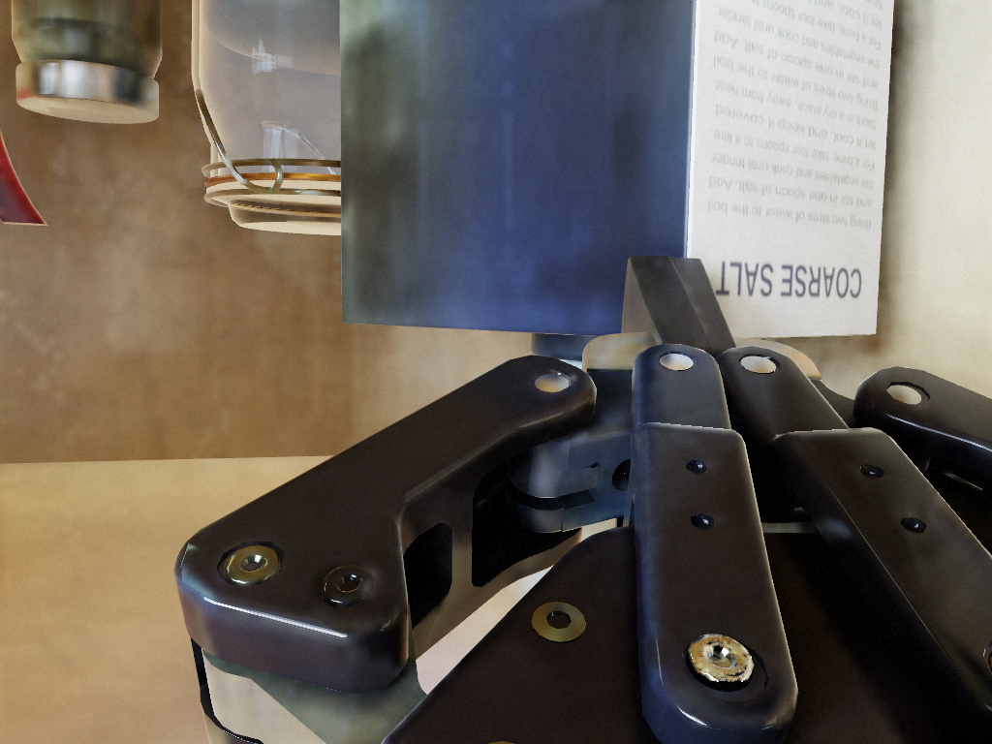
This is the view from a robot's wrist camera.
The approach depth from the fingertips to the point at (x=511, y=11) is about 7 cm.
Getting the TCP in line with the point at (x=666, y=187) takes 0 cm right and 2 cm up.
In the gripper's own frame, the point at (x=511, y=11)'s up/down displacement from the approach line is 4 cm up.
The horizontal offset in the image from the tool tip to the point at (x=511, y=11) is 3 cm left.
